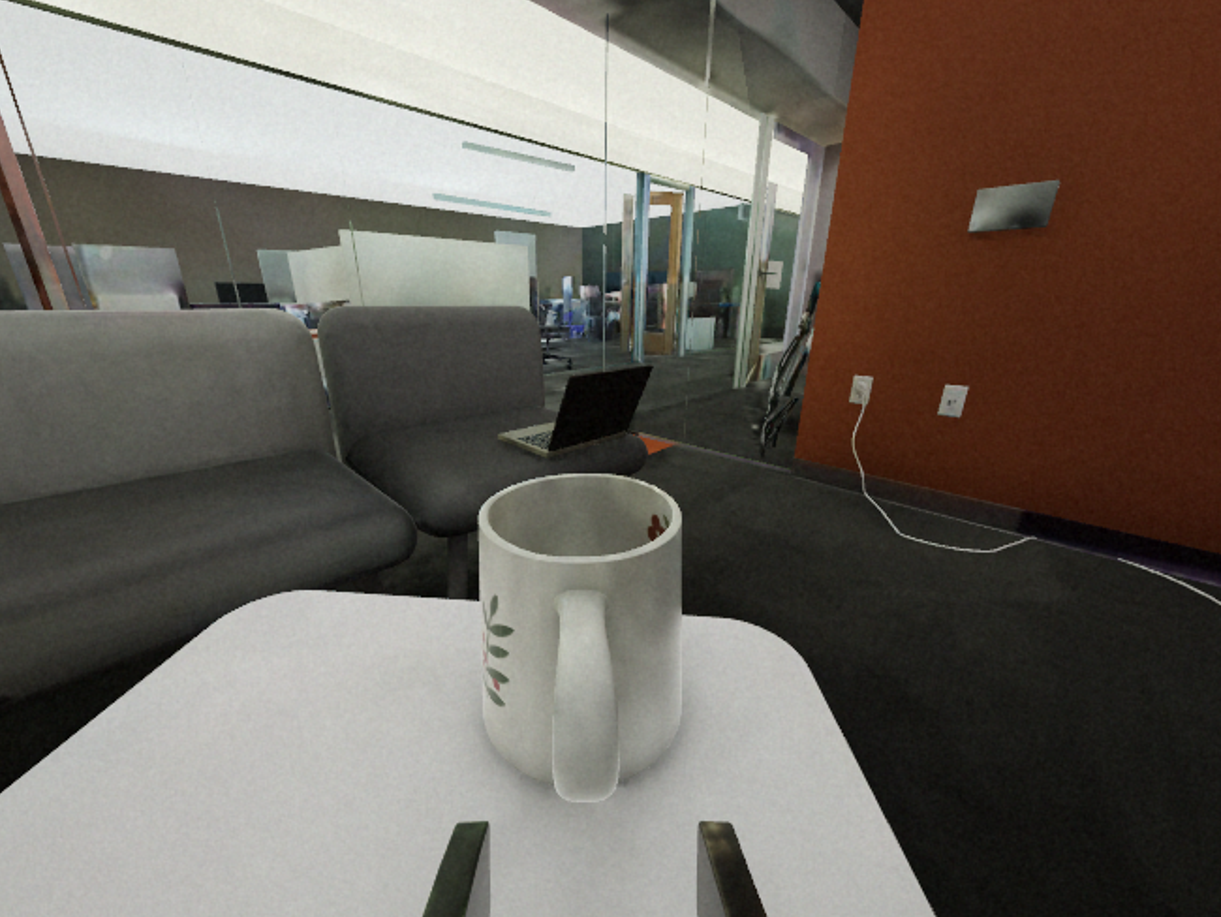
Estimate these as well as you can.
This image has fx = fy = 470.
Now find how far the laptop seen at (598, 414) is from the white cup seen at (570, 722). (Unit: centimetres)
~104.9 cm
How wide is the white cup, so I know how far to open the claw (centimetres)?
~8.5 cm
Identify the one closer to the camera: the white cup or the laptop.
the white cup
